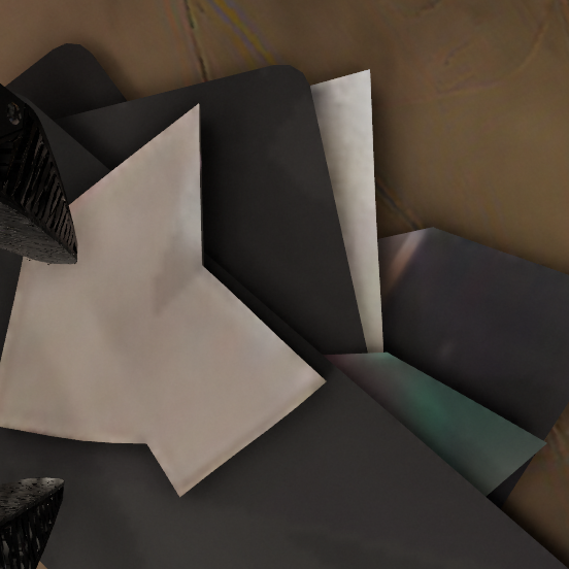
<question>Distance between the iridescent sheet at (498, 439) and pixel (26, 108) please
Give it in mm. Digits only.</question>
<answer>163</answer>
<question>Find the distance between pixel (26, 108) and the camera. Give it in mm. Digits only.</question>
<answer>149</answer>
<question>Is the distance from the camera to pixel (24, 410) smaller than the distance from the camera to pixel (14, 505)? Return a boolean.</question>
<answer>false</answer>
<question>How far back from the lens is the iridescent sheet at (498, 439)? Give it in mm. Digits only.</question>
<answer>191</answer>
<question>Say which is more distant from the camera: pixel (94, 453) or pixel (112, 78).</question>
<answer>pixel (112, 78)</answer>
